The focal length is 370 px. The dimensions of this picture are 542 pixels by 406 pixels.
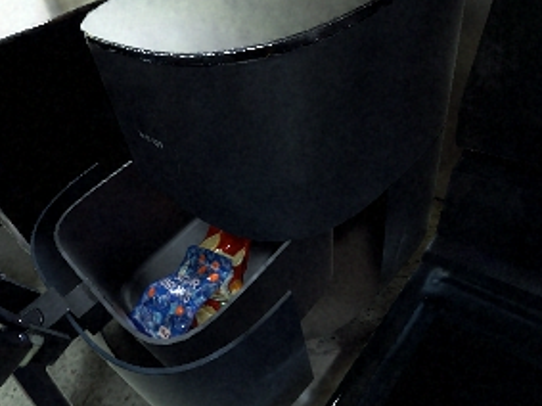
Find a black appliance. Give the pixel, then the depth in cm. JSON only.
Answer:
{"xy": [322, 104], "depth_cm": 20.4}

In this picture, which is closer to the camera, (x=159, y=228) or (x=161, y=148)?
(x=161, y=148)

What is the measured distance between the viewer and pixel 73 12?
1.184 ft

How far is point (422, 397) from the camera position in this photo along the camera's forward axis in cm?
28.5

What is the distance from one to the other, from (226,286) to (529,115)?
27.0cm

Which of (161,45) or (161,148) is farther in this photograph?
(161,148)

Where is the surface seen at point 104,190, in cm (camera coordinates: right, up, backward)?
(-17.3, 1.3, -35.5)

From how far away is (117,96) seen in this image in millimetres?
266

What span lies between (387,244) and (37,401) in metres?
0.304

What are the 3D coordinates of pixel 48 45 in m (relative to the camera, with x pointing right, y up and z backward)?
(-0.234, 0.165, -0.352)

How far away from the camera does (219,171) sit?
23.3 cm

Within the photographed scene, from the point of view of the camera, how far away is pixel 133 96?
0.245m

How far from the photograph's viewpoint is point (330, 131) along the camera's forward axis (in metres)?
0.217

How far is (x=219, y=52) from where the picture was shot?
0.179 metres

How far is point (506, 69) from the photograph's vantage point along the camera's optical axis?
0.792 feet

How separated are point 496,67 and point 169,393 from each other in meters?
0.282

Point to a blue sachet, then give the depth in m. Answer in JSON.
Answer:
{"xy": [175, 316], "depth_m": 0.347}

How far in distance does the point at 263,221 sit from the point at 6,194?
30.8 centimetres

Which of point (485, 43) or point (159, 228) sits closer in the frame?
point (485, 43)
